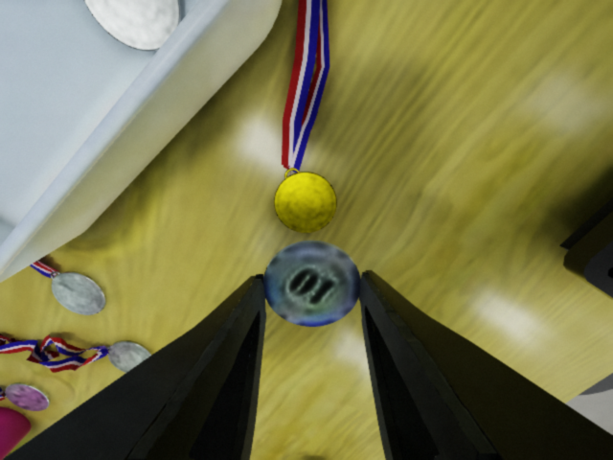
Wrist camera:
**For this image, determine the depth of the poker chip at pixel (311,291). (Unit: inches)**
3.8

**Now find how far the poker chip at pixel (311,291) is from the gold medal at pixel (305,200). (Unit: inches)**
2.3

**How far from the silver medal at pixel (82,288) is the spot at pixel (457,171)? (Unit: inches)**
9.9

**depth from camera for the spot at pixel (212,122)
(Unit: inches)**
4.9

**Please tell me the depth of the gold medal at pixel (305,200) as seen from the camera. (Unit: inches)**
5.3

**depth from camera for the silver medal at pixel (82,288)
(Unit: inches)**
6.4

**Check: the spot at pixel (457,171) nearer than 9 inches to camera?**
Yes

**How far off is the spot at pixel (0,3) from whoever took this picture? (Unit: inches)**
4.2

